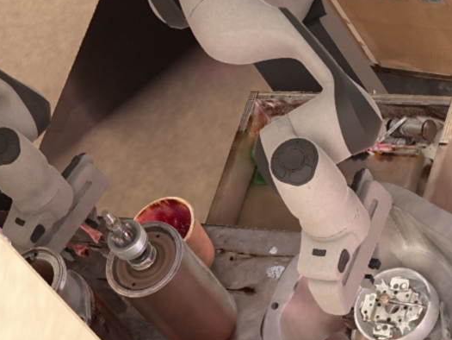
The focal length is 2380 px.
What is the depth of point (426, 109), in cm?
393.2
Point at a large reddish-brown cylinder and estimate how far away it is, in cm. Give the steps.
Pixel: (207, 310)
Edges: (143, 318), (203, 263)
Size in pixels = √((203 - 143)² + (318 - 263)²) = 81 px
Actual size ≈ 12.7 cm
Distance from the camera = focal length × actual size / size in pixels = 2380 × 12.7 / 81 = 373.2 cm
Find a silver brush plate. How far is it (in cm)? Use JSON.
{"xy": [400, 292], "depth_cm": 350.8}
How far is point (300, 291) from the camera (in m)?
3.55
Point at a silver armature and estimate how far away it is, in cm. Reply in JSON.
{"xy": [141, 257], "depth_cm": 367.1}
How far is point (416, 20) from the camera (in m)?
4.76
